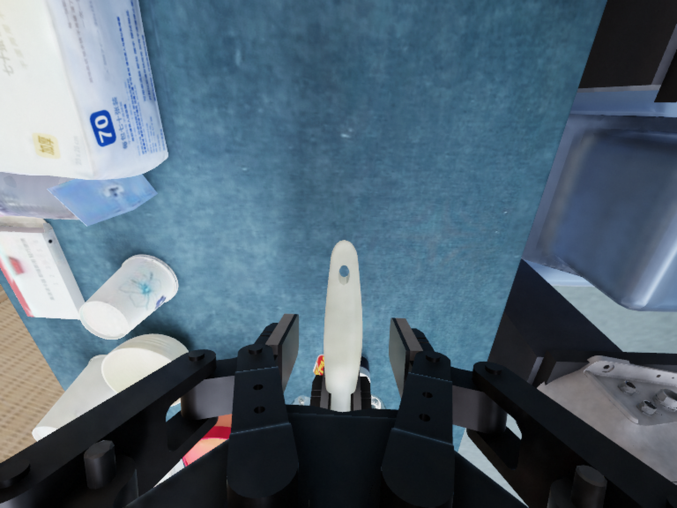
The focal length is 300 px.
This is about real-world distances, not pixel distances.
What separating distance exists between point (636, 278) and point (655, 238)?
0.053m

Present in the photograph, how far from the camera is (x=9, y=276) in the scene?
1.308 feet

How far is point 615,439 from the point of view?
36.8cm

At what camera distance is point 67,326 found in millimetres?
458

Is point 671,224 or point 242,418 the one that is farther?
point 671,224

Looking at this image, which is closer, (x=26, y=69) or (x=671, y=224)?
(x=26, y=69)

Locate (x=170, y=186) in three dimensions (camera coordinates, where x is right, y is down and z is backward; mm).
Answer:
(-197, -79, -353)

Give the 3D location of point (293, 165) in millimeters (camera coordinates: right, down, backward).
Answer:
(-51, -99, -337)

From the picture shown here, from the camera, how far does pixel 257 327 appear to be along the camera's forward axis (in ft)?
1.465

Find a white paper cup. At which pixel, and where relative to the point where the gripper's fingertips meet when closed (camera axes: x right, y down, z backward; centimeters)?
(125, 296), offset (-24.2, 0.7, -19.1)

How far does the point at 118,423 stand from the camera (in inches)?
2.79

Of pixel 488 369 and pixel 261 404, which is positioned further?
pixel 488 369

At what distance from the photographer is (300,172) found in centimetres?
34.1

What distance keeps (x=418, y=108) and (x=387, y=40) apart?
6.8 centimetres

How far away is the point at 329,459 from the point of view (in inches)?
2.51

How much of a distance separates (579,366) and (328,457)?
20.47 inches

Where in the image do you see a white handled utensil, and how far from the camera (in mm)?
[336,328], 176 mm

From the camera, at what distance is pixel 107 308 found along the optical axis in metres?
0.330

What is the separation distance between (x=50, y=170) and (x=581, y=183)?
637 mm
